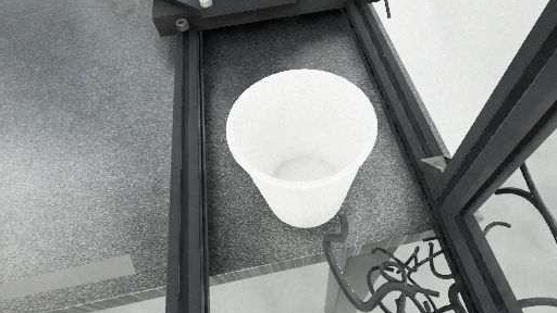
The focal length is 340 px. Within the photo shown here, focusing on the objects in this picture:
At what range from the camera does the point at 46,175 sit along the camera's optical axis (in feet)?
0.879

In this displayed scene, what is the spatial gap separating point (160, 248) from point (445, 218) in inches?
7.17

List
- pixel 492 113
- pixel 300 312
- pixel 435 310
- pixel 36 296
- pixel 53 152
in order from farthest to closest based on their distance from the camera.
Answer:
pixel 300 312 → pixel 53 152 → pixel 36 296 → pixel 435 310 → pixel 492 113

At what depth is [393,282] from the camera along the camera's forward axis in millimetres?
179

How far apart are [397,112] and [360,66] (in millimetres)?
76

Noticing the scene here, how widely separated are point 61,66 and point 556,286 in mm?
1145

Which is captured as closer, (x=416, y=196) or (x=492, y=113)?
(x=492, y=113)

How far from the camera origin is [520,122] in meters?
0.121

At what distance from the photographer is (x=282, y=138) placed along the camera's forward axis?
0.227m

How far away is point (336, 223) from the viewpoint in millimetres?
223

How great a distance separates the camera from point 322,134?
8.79 inches

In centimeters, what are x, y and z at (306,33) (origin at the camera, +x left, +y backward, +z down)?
(-2.8, -33.3, -12.3)

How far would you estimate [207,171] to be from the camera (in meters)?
0.256

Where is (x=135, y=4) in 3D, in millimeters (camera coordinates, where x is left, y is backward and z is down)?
(160, -386, -171)

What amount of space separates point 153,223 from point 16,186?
11.8 cm

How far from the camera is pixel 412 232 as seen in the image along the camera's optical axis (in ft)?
0.703

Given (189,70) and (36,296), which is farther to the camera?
(189,70)
